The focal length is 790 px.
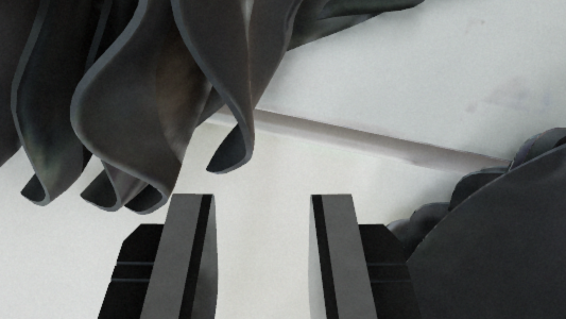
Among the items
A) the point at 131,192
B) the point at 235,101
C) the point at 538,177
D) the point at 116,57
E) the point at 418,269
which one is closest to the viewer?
the point at 116,57

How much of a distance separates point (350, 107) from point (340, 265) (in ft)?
0.554

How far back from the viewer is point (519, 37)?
0.898 feet

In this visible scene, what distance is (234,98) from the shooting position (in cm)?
15.7

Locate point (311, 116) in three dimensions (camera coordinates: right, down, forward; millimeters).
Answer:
(10, -15, 278)

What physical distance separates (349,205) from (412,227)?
0.543 feet

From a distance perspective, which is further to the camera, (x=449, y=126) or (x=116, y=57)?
(x=449, y=126)

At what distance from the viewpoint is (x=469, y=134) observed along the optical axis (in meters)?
0.284

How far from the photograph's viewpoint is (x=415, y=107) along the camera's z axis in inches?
10.98

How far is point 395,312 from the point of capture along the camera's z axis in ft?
0.359

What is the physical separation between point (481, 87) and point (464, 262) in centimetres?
6.2

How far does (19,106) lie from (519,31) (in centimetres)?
18.8

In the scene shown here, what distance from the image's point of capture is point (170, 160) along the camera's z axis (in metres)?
0.190

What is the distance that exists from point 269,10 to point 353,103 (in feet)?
0.252

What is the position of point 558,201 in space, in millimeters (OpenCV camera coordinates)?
(86, 13, 248)

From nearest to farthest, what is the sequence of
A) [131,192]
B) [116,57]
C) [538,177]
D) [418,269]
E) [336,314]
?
[336,314] → [116,57] → [131,192] → [538,177] → [418,269]

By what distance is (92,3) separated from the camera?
0.451 feet

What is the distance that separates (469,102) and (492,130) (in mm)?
14

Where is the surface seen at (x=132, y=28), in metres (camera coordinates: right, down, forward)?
(-0.025, -0.022, 0.129)

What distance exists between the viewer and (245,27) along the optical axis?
0.541 feet

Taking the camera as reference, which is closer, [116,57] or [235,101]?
[116,57]

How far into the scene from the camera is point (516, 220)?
0.252m
